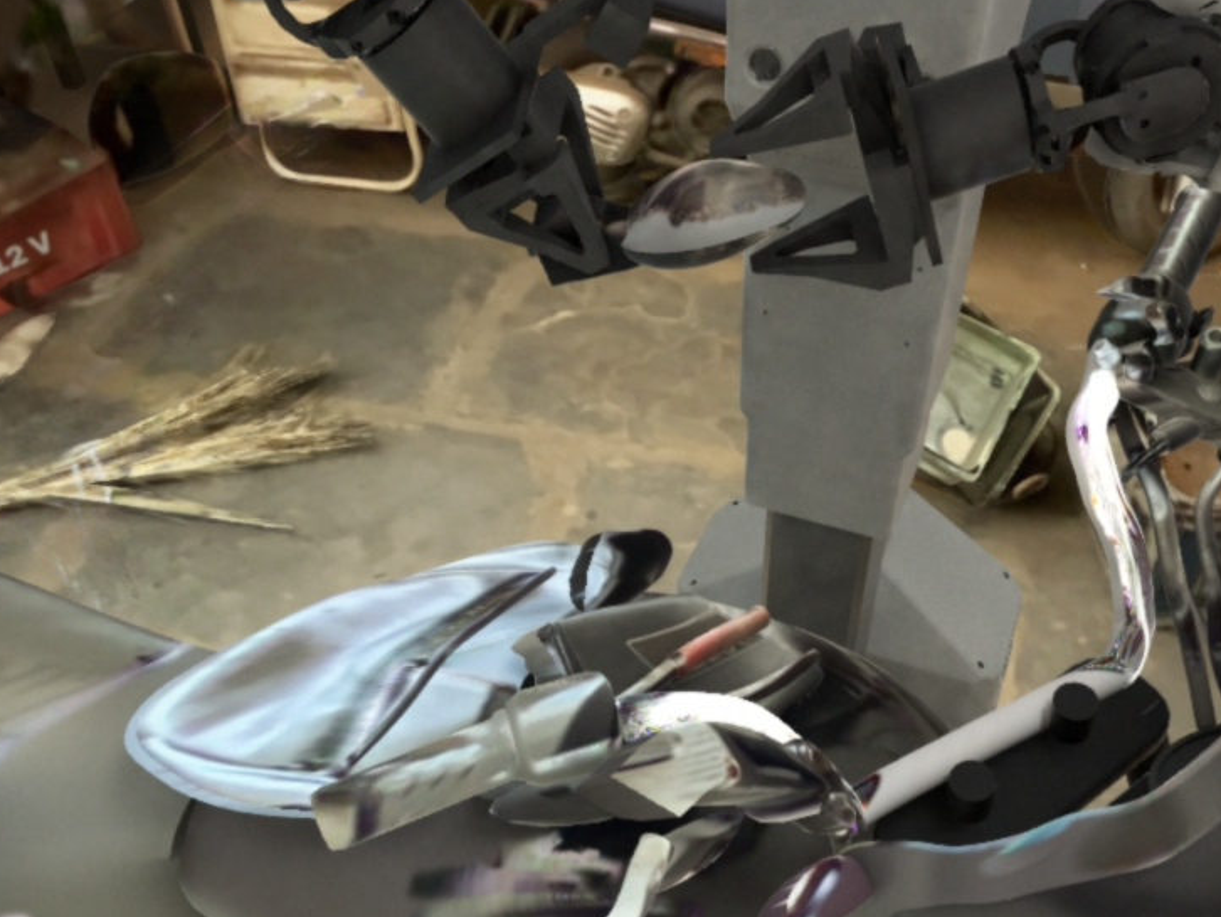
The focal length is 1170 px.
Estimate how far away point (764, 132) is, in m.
0.582
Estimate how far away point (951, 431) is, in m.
2.286
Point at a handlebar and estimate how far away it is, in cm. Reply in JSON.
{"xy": [772, 781], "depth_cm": 54.6}
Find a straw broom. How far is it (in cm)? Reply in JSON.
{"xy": [231, 446], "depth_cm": 234.5}
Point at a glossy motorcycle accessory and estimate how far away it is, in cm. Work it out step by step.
Location: (671, 214)
Edges: (655, 183), (681, 268)
Size in pixels = sqrt((681 - 655)^2 + (268 - 183)^2) = 89 px
Actual size: about 4.9 cm
Depth = focal length * actual size / size in pixels = 1170 * 4.9 / 89 = 64.4 cm
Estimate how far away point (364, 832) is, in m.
0.563
